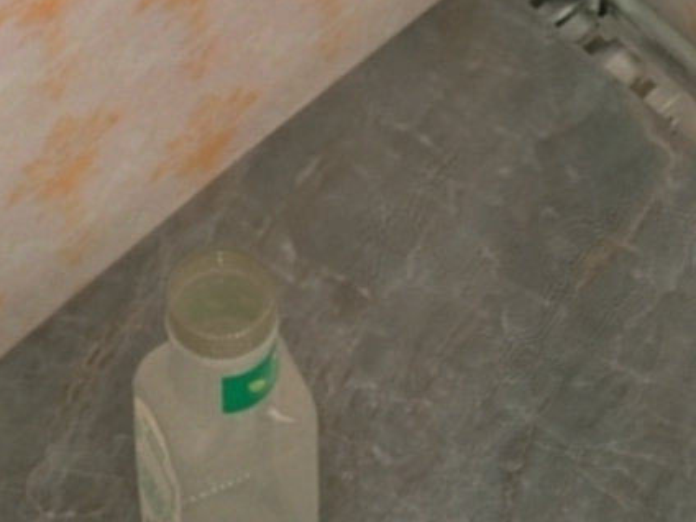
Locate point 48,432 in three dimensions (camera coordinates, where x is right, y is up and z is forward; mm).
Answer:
(-120, -69, 2179)

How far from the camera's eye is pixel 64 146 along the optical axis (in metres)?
2.12

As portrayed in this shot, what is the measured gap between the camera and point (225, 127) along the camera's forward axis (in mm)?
2216

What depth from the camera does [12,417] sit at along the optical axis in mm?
2182

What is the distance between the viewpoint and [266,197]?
2.23 meters

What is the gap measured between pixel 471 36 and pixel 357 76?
0.171 feet

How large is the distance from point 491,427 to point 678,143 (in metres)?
0.15

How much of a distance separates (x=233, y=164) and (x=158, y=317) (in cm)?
7.8

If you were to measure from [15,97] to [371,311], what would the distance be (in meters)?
0.21

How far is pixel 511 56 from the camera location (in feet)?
7.44

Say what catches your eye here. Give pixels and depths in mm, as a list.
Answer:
- clear plastic bottle (242, 494): 2054 mm

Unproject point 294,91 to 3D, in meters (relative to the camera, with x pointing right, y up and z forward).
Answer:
(-0.022, 0.070, 2.240)

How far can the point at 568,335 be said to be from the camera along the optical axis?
2.20 m

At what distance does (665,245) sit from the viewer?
2.22 meters

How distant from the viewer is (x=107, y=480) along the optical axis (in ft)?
7.11
